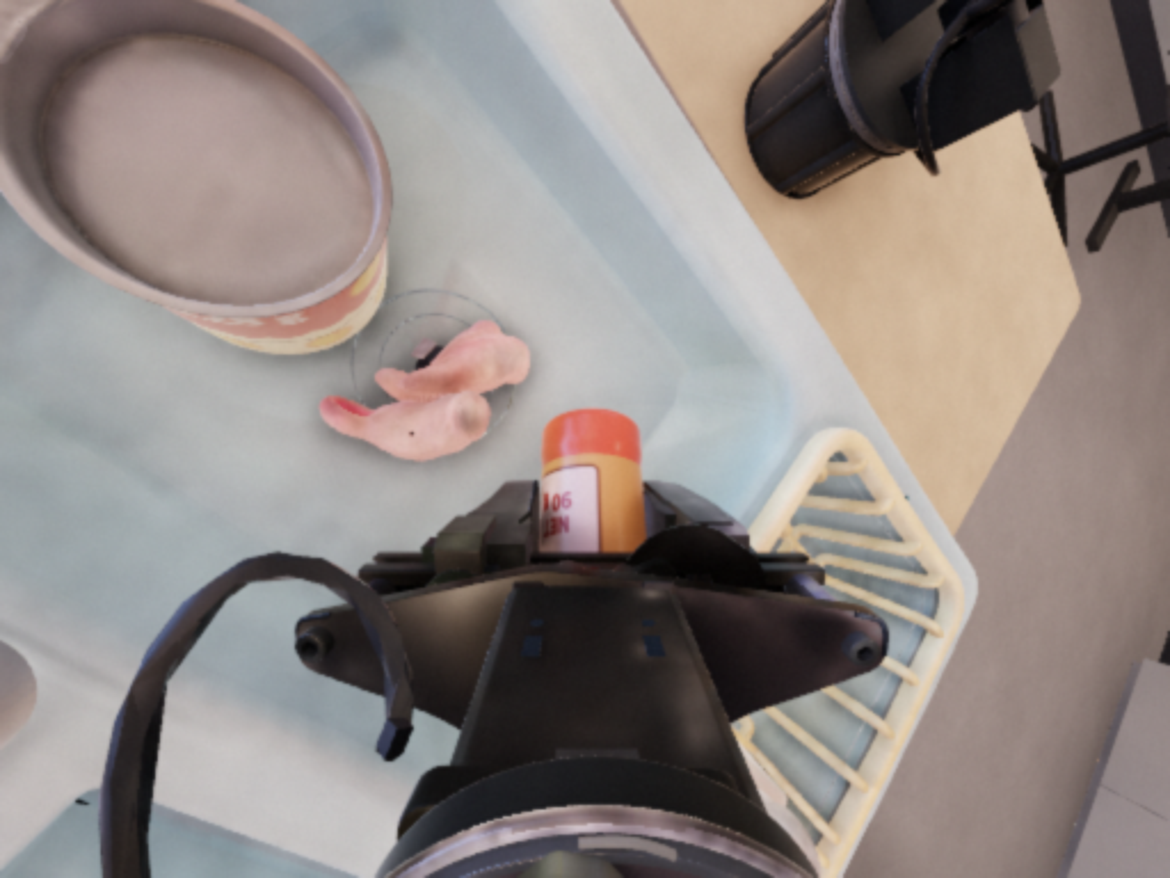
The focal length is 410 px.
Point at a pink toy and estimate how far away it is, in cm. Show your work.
Location: (451, 387)
Edges: (362, 438), (529, 355)
Size in pixels = √((529 − 362)² + (438 − 355)²) = 186 px
Actual size ≈ 6.3 cm
Distance = focal length × actual size ÷ size in pixels = 410 × 6.3 ÷ 186 = 13.9 cm
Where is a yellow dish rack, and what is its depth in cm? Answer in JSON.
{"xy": [778, 508], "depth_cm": 14.5}
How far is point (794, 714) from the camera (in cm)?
20.9
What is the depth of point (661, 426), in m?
0.196
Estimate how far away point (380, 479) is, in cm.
15.0
